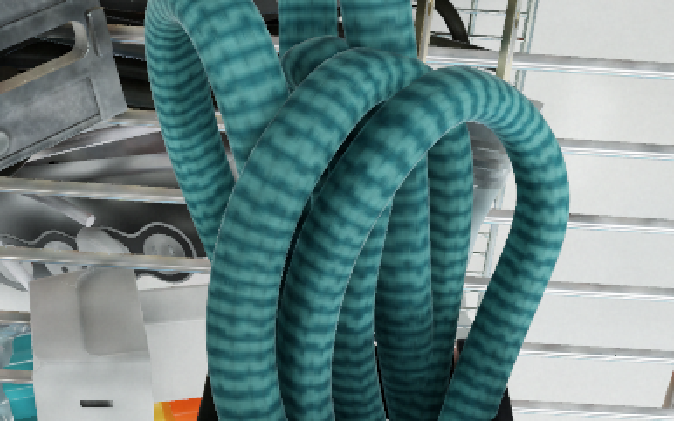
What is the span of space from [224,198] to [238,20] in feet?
0.158

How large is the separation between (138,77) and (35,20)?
51.4cm

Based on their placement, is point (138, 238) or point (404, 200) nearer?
point (404, 200)

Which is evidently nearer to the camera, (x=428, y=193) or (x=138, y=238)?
(x=428, y=193)

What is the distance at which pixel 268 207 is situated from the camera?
0.131m

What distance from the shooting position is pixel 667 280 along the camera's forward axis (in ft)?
3.730

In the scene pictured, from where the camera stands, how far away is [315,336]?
137 millimetres

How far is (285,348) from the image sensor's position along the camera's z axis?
14.0 cm

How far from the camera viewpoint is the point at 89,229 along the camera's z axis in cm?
76.3

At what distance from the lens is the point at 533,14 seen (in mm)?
870

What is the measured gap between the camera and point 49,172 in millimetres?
787

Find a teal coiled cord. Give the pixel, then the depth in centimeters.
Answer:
[297, 399], 14.1 centimeters

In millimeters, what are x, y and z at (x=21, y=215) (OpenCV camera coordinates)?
(-215, 4, 790)

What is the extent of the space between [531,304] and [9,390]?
0.700 m

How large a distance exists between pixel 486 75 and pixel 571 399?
113.2 cm

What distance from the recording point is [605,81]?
1.022 metres

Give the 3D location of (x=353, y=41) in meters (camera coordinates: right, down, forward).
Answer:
(0.002, -0.020, 0.139)
